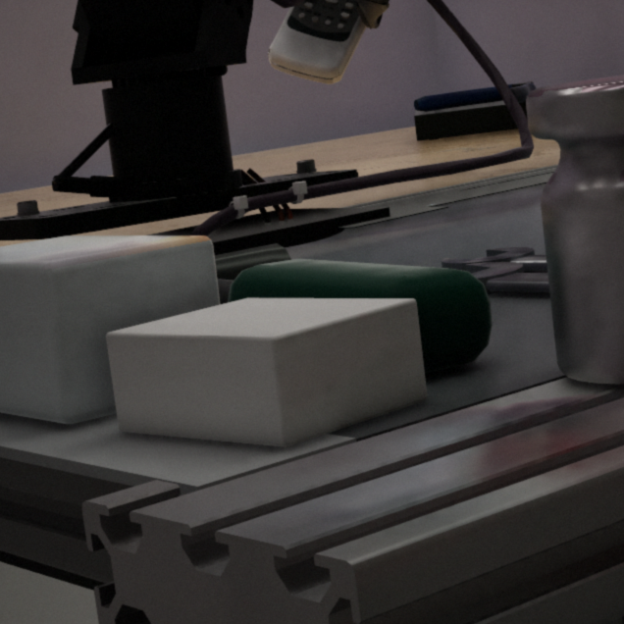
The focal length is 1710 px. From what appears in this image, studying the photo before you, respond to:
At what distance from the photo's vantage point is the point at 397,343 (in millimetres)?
402

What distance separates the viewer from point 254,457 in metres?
0.37

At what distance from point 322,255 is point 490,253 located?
0.426 ft

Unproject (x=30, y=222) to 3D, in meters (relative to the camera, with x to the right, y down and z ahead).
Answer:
(-0.134, -0.043, 0.811)

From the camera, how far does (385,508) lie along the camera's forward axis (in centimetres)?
31.9

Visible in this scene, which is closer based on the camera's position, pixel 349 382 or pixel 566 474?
pixel 566 474

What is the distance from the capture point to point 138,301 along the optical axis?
0.44m

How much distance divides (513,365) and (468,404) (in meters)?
0.04

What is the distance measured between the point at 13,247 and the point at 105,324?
69 mm

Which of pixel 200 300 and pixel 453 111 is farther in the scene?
pixel 453 111

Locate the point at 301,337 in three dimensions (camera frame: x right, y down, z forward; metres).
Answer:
(-0.002, 0.006, 0.380)

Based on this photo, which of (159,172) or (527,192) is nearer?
(159,172)

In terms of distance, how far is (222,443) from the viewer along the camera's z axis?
1.289 ft

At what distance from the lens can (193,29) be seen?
86.4cm

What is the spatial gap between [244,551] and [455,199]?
635 mm

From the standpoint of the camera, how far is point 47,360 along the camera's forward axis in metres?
0.43

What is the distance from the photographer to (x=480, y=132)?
1.62 meters
